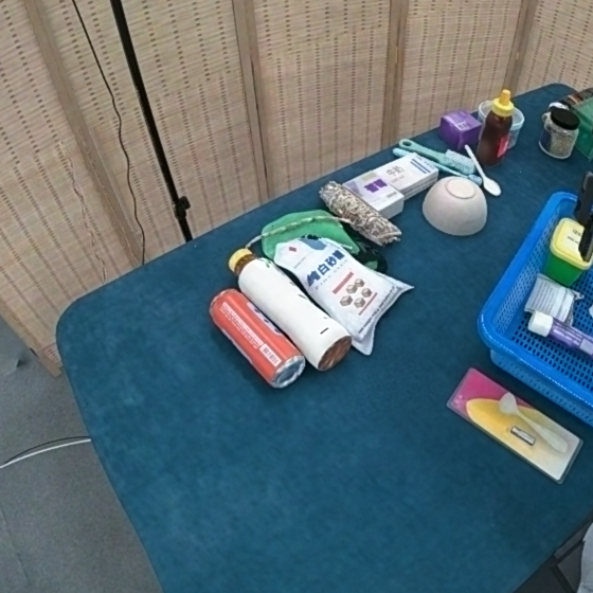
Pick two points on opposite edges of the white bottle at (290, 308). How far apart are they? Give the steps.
Real size ≈ 5.6 cm
Edges: (275, 324), (304, 294)
Size in the image = √((304 - 275)² + (324 - 294)²) = 42 px
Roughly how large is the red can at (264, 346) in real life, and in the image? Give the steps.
Real size ≈ 15.8 cm
Edges: (216, 296), (295, 378)
Size in the image = √((295 - 216)² + (378 - 296)²) = 114 px
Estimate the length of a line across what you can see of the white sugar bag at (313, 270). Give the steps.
Real size ≈ 18.3 cm
Edges: (276, 246), (381, 315)
Size in the image = √((381 - 276)² + (315 - 246)²) = 126 px
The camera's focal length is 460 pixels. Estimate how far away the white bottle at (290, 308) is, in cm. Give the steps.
Distance from the camera = focal length × real size / size in the image = 460 × 5.6 / 42 = 61.3 cm
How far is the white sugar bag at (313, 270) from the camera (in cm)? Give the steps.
Distance from the camera = focal length × real size / size in the image = 460 × 18.3 / 126 = 66.8 cm
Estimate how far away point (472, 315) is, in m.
0.659
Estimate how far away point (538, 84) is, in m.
1.404
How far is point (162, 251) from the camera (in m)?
1.418
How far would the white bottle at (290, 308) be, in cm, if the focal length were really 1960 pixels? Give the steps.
Distance from the camera = focal length × real size / size in the image = 1960 × 5.6 / 42 = 261.3 cm
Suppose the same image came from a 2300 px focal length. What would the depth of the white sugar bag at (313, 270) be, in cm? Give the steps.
Distance from the camera = focal length × real size / size in the image = 2300 × 18.3 / 126 = 334.0 cm
